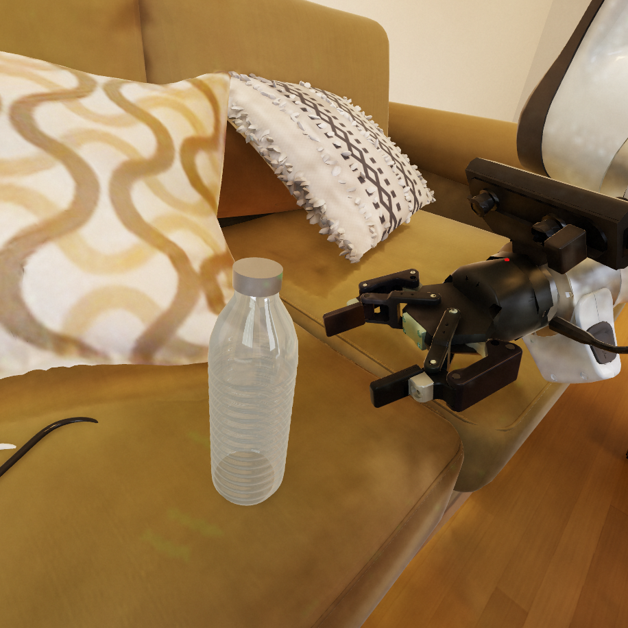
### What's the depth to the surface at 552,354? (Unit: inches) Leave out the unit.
12.8

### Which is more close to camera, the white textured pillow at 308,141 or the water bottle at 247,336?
water bottle

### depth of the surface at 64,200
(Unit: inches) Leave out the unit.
12.9

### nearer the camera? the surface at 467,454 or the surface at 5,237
surface at 5,237

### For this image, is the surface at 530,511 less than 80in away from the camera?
Yes.

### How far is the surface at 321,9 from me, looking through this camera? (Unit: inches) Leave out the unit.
34.2

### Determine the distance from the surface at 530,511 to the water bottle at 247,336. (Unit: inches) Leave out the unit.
34.9

